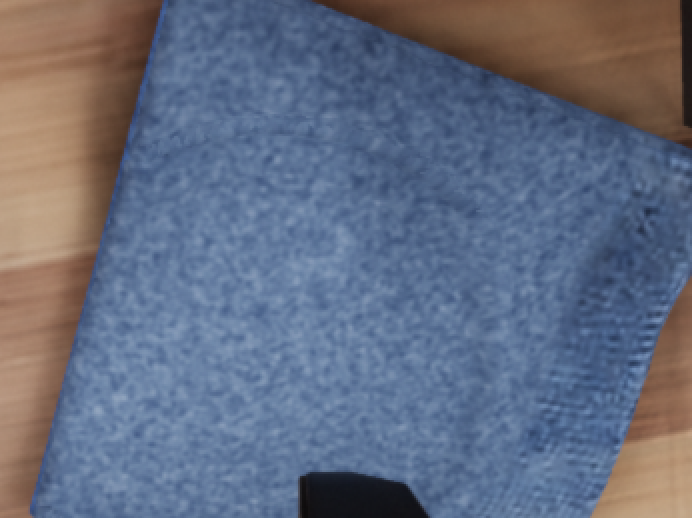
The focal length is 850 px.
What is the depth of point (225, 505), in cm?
15.9
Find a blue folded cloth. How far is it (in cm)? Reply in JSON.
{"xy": [521, 243], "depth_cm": 14.5}
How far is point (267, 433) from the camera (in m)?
0.15
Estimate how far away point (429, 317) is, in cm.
15.1
